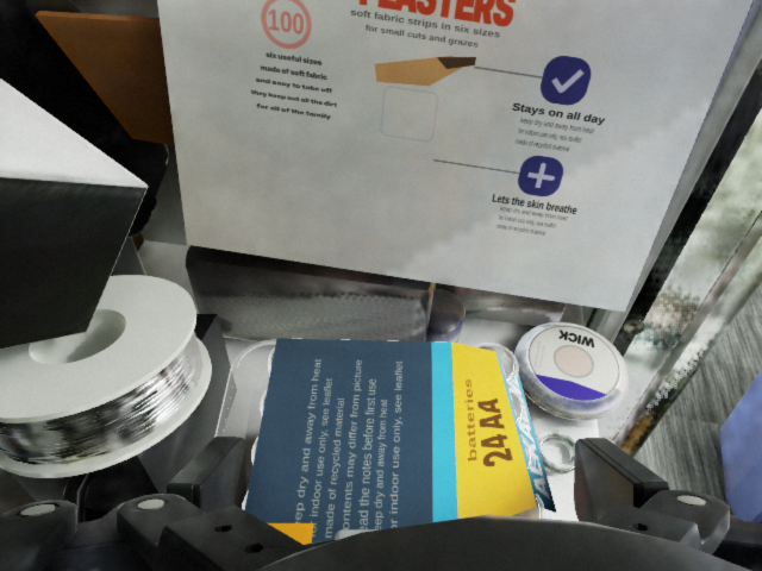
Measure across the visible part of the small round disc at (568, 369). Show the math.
Physical span ≈ 4.2 cm
Edges: (517, 344), (624, 398)
Apparent span = √((624 - 517)² + (398 - 344)²) = 120 px
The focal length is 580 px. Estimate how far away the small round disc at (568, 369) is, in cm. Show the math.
Distance from the camera = focal length · physical span / apparent span = 580 · 4.2 / 120 = 20.3 cm
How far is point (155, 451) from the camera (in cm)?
15.1
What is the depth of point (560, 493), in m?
0.20
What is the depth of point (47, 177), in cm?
11.3
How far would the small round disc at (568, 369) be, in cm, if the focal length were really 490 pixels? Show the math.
Distance from the camera = focal length · physical span / apparent span = 490 · 4.2 / 120 = 17.1 cm
